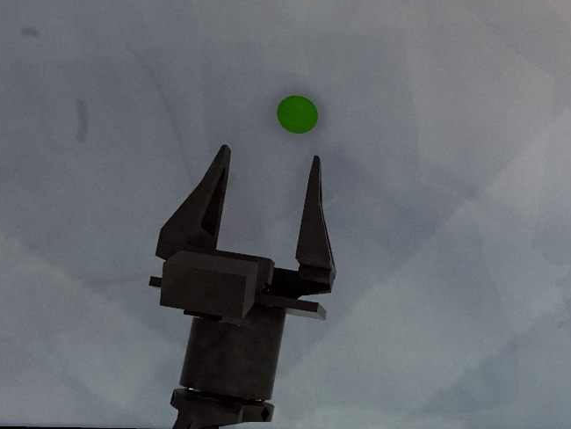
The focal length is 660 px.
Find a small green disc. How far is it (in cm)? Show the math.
Pixel: (291, 107)
Opposite edges: (276, 115), (318, 115)
Size in pixels = 318 - 276 = 42 px
Actual size ≈ 3.0 cm
Distance = focal length * actual size / size in pixels = 660 * 3.0 / 42 = 47.1 cm
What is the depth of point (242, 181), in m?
0.527
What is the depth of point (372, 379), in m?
0.622
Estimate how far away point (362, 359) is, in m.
0.611
